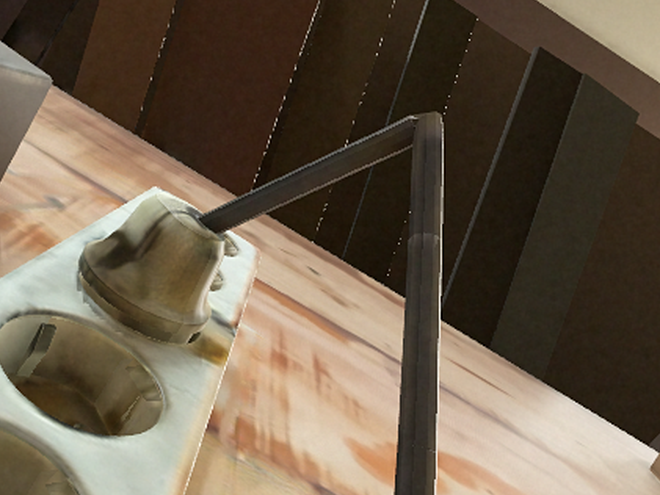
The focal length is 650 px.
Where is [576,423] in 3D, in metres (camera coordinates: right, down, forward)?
(0.209, 0.153, 0.597)

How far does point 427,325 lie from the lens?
0.407 ft

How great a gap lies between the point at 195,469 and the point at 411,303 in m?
0.11

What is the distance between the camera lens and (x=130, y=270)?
0.520ft

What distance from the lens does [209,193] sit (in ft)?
1.81

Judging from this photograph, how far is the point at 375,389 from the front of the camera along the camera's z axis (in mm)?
370

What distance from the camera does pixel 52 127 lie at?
0.45 metres

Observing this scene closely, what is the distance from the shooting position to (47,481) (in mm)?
101

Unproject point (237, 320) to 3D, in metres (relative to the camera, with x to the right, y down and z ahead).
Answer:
(-0.030, 0.023, 0.205)

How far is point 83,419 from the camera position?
5.68 inches

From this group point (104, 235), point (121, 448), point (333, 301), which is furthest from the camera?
point (333, 301)

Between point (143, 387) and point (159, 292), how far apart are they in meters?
0.03

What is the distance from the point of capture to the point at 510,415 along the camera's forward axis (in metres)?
0.49

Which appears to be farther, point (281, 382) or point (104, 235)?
point (281, 382)

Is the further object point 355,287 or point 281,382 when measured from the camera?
point 355,287

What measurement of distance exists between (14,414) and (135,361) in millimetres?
44

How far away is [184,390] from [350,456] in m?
0.15
